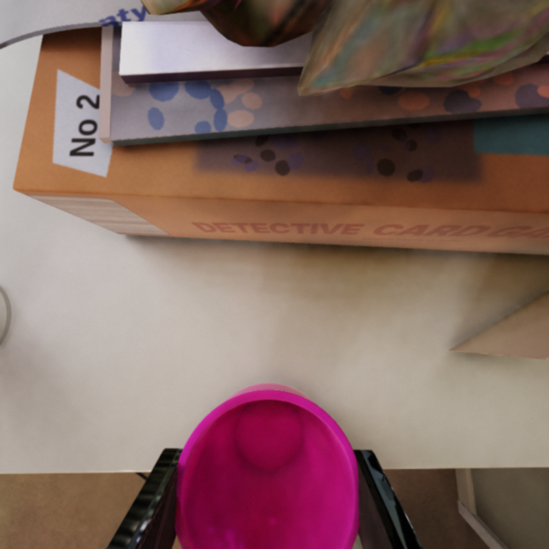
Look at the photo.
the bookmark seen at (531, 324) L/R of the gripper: right
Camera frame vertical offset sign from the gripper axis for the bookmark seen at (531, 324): up
